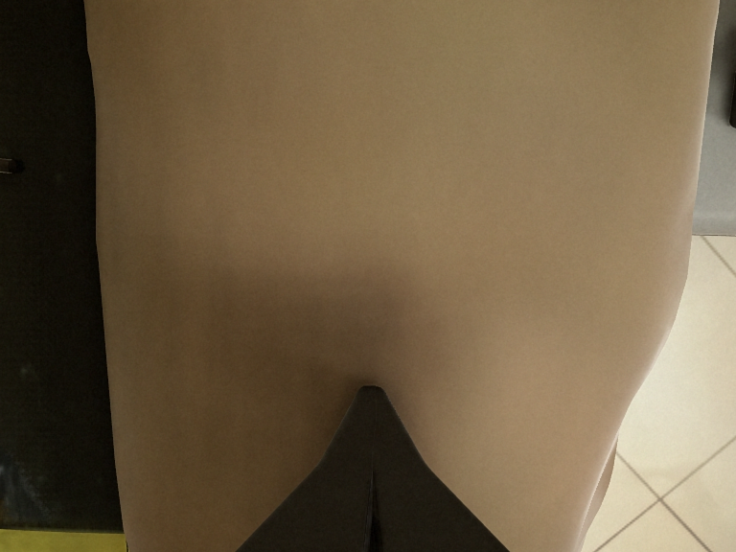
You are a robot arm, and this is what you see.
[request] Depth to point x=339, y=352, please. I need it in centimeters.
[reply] 11.2
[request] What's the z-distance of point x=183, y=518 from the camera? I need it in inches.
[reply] 5.3
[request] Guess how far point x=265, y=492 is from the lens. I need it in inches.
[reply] 4.7
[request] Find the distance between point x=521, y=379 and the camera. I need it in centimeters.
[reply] 11.8
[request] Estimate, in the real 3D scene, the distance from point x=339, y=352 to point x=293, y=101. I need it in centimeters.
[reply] 5.2
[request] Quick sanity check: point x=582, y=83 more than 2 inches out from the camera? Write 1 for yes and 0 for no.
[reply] 1
